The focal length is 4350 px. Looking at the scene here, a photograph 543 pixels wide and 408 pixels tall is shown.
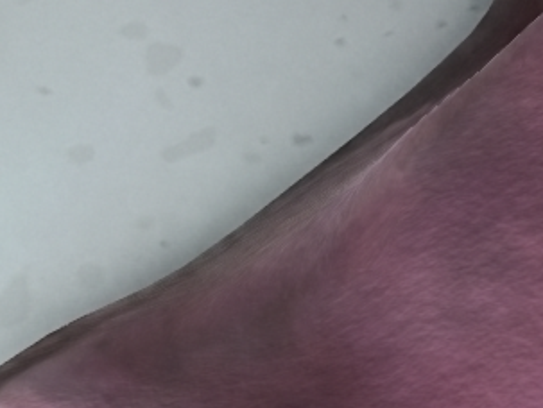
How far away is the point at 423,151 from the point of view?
567 mm

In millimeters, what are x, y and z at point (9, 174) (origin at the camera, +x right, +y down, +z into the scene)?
(-38, -4, 634)

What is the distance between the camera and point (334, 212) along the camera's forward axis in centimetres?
58.4

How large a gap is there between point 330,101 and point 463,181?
0.283 feet

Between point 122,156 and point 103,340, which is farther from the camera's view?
point 122,156

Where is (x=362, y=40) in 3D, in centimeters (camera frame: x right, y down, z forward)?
(1.4, -2.4, 64.5)

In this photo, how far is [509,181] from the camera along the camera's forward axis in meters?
0.550

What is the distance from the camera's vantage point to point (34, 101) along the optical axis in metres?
0.641

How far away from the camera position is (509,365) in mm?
534

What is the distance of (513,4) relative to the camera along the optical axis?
2.082 ft

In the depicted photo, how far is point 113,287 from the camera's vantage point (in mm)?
623

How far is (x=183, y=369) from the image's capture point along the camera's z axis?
571 millimetres

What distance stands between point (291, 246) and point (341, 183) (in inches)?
1.00

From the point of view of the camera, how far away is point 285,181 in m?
0.632

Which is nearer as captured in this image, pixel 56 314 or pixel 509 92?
pixel 509 92

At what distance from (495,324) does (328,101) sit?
4.23 inches

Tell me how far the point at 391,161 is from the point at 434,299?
1.29 inches

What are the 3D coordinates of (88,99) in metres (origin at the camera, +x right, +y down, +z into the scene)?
(-0.027, -0.015, 0.641)

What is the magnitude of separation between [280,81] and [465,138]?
0.084m

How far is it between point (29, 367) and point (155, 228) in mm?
47
